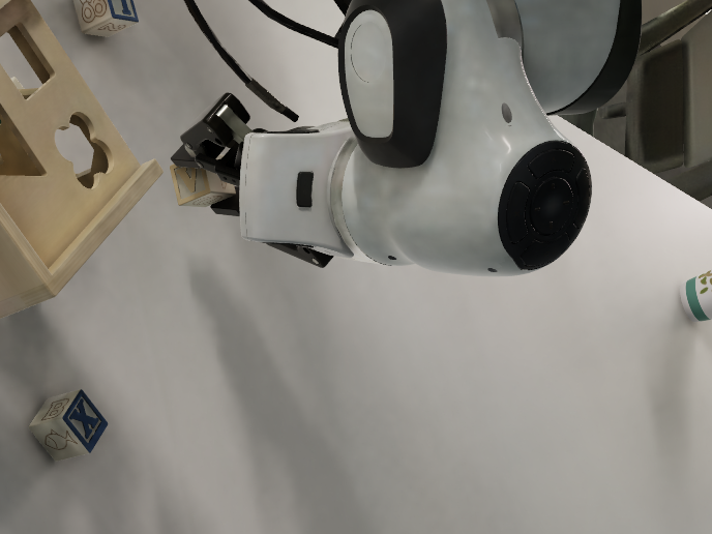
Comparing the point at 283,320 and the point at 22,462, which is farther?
the point at 283,320

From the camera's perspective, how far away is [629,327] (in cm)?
182.1

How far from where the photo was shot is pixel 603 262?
181.4 centimetres

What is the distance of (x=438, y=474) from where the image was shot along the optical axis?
1366 millimetres

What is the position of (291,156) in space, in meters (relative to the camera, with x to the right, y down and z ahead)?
(-0.037, -0.064, 0.912)

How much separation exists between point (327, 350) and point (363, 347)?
0.06 metres

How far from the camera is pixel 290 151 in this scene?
35.91 inches

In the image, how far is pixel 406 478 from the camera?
4.331 feet

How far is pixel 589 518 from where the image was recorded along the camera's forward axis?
5.201ft

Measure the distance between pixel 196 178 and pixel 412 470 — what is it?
0.37 meters

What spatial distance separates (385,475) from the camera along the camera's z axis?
129.5 centimetres

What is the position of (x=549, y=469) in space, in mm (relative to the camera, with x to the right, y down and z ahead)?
(190, 199, 1544)

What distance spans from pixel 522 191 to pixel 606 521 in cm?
87.1

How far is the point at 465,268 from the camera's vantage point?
0.86 m

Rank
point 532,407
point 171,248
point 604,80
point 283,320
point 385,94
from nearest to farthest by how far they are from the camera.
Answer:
point 385,94 < point 604,80 < point 171,248 < point 283,320 < point 532,407

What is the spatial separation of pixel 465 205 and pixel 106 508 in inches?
13.34

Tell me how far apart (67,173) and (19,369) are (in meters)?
0.17

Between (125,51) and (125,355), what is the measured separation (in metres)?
0.24

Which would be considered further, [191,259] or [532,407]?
[532,407]

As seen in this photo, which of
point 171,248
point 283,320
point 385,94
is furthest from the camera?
point 283,320

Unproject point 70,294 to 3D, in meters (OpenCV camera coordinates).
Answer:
(-0.189, 0.018, 1.044)

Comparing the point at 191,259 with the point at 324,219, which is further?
the point at 191,259

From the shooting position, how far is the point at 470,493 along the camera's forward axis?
1.40 meters
